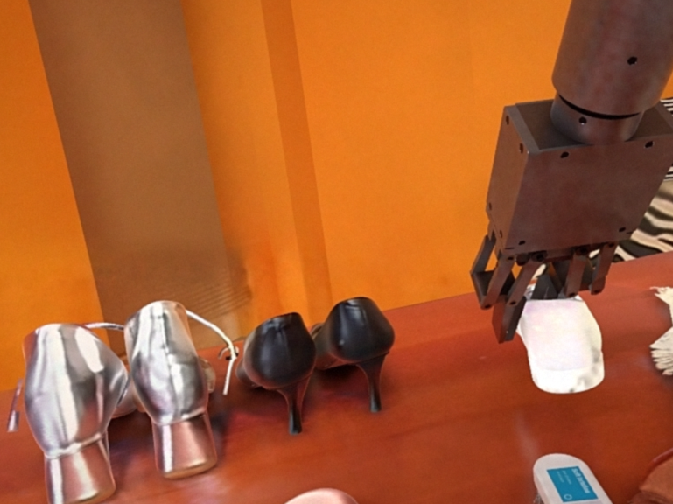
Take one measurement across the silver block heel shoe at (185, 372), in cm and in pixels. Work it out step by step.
True size: about 14.0 cm
Edges: (176, 302), (198, 473)
Apparent size = sqrt((198 - 176)^2 + (473 - 302)^2) = 172 px
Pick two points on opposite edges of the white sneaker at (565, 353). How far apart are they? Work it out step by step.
True size: about 7.0 cm
Edges: (547, 300), (579, 391)
Apparent size = sqrt((579 - 547)^2 + (391 - 300)^2) = 96 px
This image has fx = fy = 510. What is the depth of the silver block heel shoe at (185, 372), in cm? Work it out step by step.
Depth = focal length * true size / apparent size = 510 * 14.0 / 172 = 41.5 cm
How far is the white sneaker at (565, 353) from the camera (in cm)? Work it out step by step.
Depth = focal length * true size / apparent size = 510 * 7.0 / 96 = 37.2 cm
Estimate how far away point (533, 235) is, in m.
0.30
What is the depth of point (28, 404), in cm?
38.4
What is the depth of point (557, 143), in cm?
25.1
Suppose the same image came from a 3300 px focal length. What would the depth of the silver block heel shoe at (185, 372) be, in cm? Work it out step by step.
Depth = focal length * true size / apparent size = 3300 * 14.0 / 172 = 268.6 cm
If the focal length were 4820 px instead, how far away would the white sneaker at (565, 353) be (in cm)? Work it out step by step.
Depth = focal length * true size / apparent size = 4820 * 7.0 / 96 = 351.5 cm
